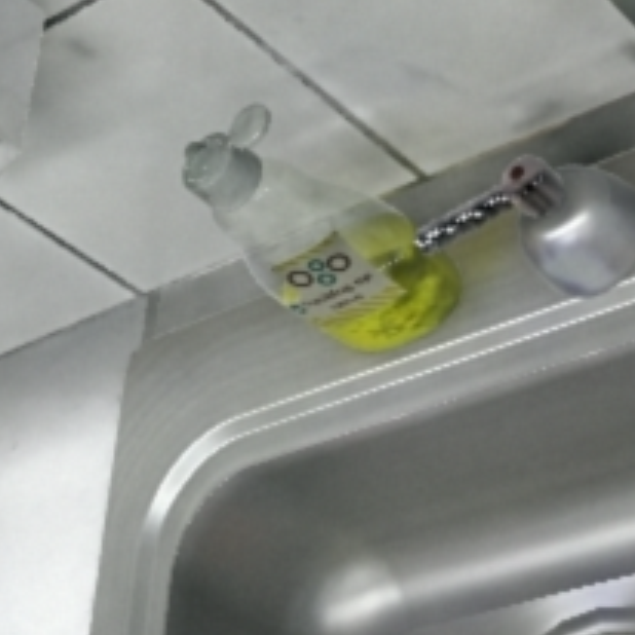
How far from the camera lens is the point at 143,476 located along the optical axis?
1001mm

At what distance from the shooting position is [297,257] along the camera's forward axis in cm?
85.4

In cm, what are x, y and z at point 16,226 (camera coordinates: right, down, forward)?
(-16.5, -5.0, 102.5)

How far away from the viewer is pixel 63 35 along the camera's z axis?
2.900ft

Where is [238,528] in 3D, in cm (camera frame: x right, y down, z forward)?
(-4.1, 11.1, 98.8)

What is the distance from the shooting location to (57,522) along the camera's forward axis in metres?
1.039

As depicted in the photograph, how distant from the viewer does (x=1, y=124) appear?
819 mm

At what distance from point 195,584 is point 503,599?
0.160 meters

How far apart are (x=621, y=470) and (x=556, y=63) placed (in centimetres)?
20.4

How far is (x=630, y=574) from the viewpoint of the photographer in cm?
92.7

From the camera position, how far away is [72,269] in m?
1.058

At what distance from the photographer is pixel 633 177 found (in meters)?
0.865
